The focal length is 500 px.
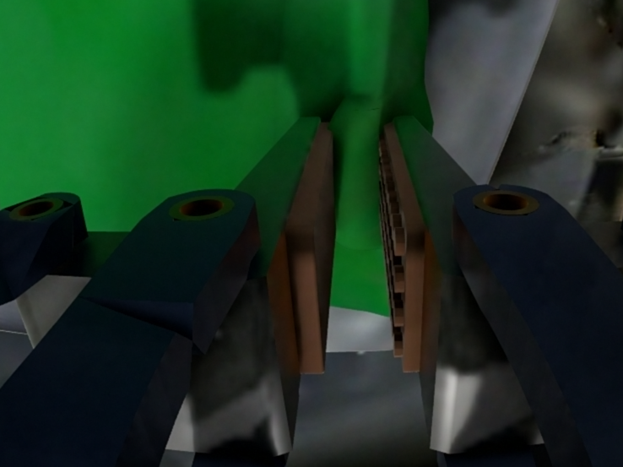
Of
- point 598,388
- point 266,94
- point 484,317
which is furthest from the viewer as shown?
point 266,94

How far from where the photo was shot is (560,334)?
0.024 meters

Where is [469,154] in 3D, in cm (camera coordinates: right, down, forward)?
(4.8, -2.4, 14.5)

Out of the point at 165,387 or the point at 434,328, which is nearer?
the point at 165,387

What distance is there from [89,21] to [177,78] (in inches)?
0.92

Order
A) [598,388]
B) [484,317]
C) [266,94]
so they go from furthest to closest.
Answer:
[266,94], [484,317], [598,388]

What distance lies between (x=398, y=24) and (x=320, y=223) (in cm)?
5.5

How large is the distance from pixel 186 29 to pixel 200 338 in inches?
3.31

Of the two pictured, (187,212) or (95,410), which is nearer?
(95,410)

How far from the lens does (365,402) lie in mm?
262

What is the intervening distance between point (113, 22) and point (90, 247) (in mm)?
66

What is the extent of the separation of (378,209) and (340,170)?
0.049 ft

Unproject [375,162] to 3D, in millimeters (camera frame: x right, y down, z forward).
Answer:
(12, -14, 95)

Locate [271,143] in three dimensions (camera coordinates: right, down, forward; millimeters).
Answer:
(-9, -20, 112)

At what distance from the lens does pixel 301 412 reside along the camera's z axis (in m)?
0.259

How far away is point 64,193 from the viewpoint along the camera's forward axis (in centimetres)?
5.0

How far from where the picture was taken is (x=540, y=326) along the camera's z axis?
0.083ft

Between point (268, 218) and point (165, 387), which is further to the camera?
point (268, 218)

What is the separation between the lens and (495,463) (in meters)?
0.047

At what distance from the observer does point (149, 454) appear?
0.073 feet

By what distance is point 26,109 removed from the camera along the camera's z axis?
4.01 inches

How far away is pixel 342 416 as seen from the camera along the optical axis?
0.862ft

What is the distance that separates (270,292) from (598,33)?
16.6 cm
